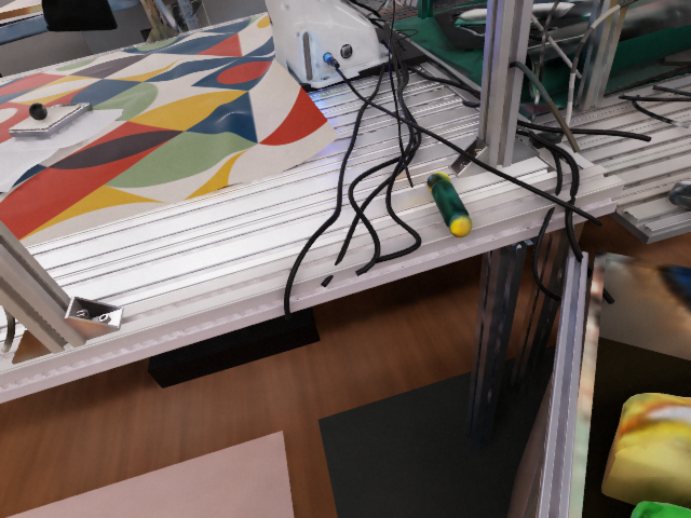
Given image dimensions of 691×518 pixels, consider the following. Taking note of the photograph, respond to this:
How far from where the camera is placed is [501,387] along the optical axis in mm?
1047

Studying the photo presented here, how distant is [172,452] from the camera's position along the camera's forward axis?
3.504ft

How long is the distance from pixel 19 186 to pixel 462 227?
2.236ft

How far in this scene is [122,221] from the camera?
20.66 inches

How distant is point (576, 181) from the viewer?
0.425 meters

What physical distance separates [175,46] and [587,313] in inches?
47.03

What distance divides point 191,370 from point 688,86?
4.175 ft

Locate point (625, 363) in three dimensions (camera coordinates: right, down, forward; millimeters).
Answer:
(323, 120, 471)

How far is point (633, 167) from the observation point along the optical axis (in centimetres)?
51.5

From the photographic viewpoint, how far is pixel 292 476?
3.208ft

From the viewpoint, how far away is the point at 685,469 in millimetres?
294

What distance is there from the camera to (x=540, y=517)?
270 mm

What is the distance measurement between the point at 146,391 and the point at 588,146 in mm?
1262

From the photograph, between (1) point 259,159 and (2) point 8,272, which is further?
(1) point 259,159

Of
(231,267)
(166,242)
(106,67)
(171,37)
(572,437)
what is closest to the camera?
(572,437)

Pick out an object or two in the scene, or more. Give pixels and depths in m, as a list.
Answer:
- toy (436, 179): 0.441 m

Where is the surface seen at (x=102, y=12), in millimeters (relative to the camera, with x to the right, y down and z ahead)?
(-792, -802, 1331)

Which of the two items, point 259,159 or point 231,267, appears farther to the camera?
point 259,159
